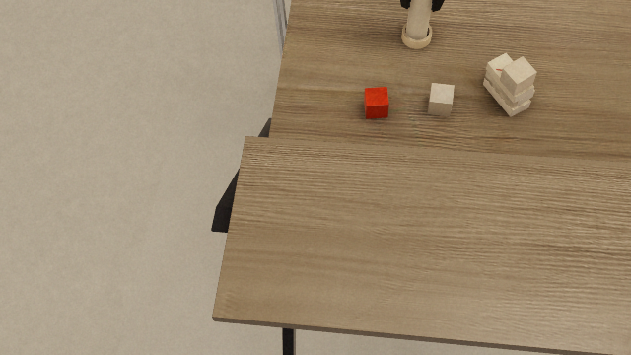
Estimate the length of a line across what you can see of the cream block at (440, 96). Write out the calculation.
Real span: about 4.2 cm
Edge pixels: (438, 116), (442, 84)
Span in the image = sqrt((442 - 438)^2 + (116 - 84)^2) = 32 px
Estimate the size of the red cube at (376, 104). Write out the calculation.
Real span: about 3.9 cm
Edge pixels: (375, 87), (377, 118)
Span in the image = sqrt((377 - 375)^2 + (118 - 87)^2) = 31 px
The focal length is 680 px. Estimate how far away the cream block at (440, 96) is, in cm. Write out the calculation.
Distance = focal length * real span / span in the image = 680 * 4.2 / 32 = 89.2 cm
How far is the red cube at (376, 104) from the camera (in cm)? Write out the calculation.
Distance = focal length * real span / span in the image = 680 * 3.9 / 31 = 85.5 cm
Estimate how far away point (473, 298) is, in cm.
63.5
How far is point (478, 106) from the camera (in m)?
0.896
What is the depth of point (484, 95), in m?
0.904
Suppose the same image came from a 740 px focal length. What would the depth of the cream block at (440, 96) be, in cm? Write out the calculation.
Distance = focal length * real span / span in the image = 740 * 4.2 / 32 = 97.1 cm
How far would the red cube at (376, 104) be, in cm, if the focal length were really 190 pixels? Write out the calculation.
Distance = focal length * real span / span in the image = 190 * 3.9 / 31 = 23.9 cm
